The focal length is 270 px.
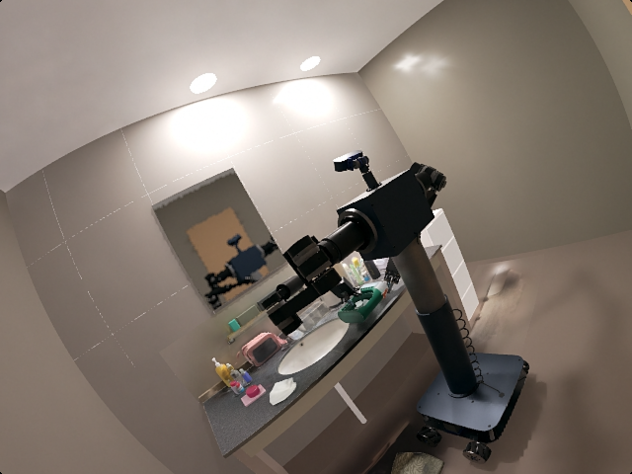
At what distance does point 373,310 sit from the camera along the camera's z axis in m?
1.430

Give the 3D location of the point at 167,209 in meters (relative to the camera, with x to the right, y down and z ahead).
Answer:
(-0.887, -0.162, 1.448)

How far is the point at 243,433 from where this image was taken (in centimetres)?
91.1

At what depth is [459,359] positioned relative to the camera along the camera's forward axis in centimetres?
103.8

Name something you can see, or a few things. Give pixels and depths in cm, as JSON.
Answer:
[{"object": "crumpled white sheet", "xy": [275, 396], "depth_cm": 109.1}, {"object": "pink toiletry bag", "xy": [271, 345], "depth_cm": 152.4}]

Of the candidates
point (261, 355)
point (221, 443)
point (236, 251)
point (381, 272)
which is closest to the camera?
point (221, 443)

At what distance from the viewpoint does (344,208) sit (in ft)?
3.186

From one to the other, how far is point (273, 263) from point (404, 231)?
3.383 ft

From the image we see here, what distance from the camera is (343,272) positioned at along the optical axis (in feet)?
5.856

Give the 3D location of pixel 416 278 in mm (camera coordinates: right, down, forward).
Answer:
(390, 163, 999)

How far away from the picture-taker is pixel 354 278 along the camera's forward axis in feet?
6.158

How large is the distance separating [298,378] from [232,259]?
82.1 centimetres

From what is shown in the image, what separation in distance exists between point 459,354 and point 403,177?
0.826m

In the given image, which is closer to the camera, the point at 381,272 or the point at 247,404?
the point at 247,404

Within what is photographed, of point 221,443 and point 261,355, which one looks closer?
point 221,443

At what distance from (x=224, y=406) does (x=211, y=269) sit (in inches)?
31.37

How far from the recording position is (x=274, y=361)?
1.445m

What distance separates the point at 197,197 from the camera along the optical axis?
155.8 centimetres
